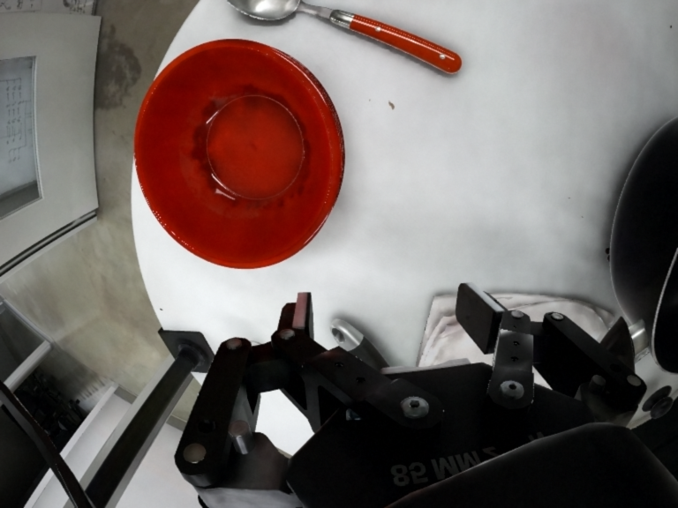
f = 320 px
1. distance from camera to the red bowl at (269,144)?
~23.5 cm
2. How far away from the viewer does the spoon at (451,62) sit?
~18.8 cm
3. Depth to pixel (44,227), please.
~91.9 cm
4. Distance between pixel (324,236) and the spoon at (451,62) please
~18.2 cm
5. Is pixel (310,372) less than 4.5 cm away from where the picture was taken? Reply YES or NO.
NO
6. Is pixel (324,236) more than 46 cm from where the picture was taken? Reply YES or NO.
NO
